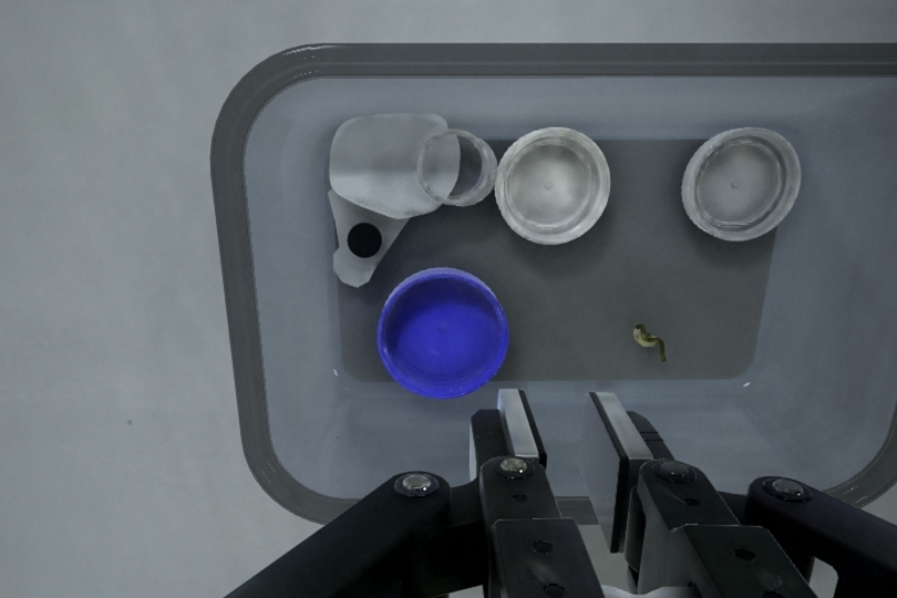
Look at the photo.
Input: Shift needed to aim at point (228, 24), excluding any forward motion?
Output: Move the gripper 87 millimeters left and 98 millimeters up.
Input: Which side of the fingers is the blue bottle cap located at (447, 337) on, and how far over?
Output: It's 26 millimeters left.
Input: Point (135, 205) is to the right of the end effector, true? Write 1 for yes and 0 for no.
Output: 0
